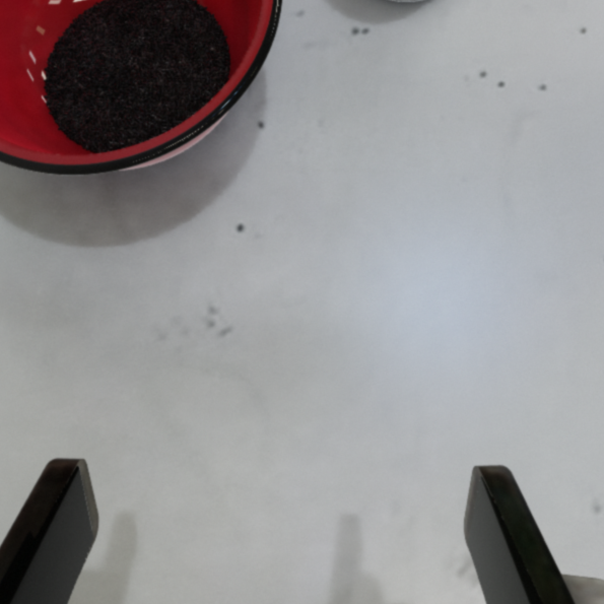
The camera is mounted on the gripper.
- Please compare the point at x=80, y=465 and the point at x=572, y=331 and say which is nearer to the camera.
A. the point at x=80, y=465
B. the point at x=572, y=331
- A.
- Going by depth from the camera, is the point at x=19, y=602 the nearer one relative to the point at x=104, y=308?
A. Yes
B. No
- A.
- Need depth of the point at x=74, y=251 from the camera.
A. 160 mm
B. 765 mm
C. 270 mm
D. 455 mm
- C.
